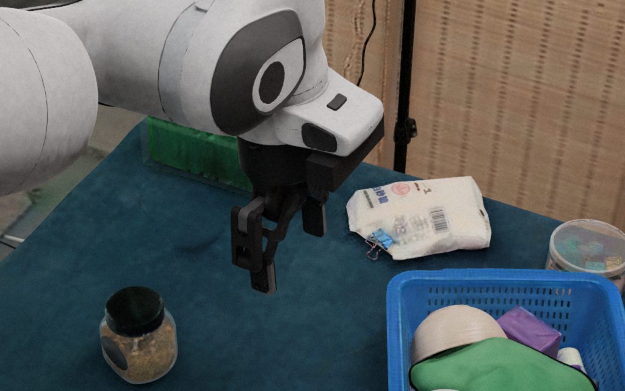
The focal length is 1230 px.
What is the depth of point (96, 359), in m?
1.456
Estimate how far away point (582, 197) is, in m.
2.256
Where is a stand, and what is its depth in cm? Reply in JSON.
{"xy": [401, 128], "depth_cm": 198.0}
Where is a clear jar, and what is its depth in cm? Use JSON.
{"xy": [155, 361], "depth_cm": 140.2}
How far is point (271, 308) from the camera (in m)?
1.525
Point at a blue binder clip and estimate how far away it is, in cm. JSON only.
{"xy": [381, 234], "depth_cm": 160.2}
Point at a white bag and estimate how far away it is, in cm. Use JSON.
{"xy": [409, 220], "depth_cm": 160.8}
